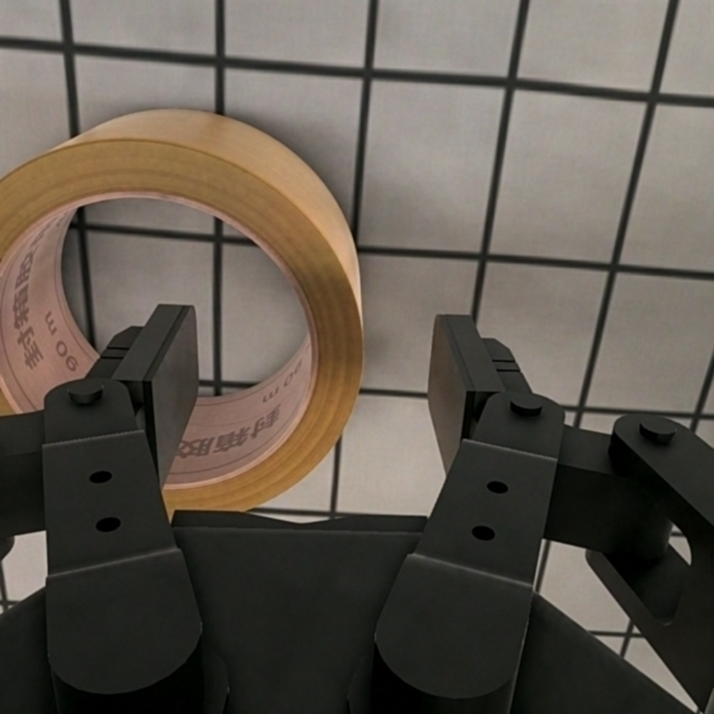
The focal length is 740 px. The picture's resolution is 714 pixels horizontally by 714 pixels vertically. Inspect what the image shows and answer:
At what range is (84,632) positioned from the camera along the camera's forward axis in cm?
6.1

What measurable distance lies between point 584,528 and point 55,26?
17.2 cm

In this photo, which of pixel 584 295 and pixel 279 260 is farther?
pixel 584 295

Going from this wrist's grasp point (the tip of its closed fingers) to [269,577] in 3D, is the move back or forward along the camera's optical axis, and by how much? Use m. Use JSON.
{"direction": "back", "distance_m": 0.075}

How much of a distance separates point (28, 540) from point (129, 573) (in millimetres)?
215

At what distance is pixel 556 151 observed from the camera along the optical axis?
0.666ft

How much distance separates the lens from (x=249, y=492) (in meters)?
0.192

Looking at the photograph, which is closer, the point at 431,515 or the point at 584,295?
the point at 431,515

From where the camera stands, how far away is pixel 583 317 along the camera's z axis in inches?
8.83

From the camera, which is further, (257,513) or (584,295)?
(257,513)

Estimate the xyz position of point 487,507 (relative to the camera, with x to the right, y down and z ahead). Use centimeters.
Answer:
(1.5, 1.7, 8.3)

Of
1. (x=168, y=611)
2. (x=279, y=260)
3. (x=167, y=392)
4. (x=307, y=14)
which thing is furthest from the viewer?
(x=307, y=14)

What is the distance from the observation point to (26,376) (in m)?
0.188

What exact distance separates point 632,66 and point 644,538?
0.135 metres

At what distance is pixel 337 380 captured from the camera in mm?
179

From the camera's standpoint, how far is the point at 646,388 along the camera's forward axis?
23.5cm

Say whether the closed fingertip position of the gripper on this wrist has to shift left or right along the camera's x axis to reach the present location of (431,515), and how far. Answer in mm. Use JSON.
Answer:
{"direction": "right", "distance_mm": 17}

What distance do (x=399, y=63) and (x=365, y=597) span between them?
0.153 metres

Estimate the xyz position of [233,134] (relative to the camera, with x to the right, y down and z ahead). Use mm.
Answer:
(-30, -54, 180)

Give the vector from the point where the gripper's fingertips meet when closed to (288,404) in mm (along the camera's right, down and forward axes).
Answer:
(-9, 12, 43)

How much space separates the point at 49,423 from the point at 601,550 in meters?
0.083

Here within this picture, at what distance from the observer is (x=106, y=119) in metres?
0.197

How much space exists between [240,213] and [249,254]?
54 millimetres

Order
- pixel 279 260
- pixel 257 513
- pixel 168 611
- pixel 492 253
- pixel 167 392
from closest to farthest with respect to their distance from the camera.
pixel 168 611 → pixel 167 392 → pixel 279 260 → pixel 492 253 → pixel 257 513

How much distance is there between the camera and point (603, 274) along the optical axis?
0.218 metres

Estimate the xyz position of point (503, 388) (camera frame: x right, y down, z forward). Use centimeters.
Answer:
(2.4, 0.5, 12.3)

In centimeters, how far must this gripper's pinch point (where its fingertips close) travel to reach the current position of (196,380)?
2.6
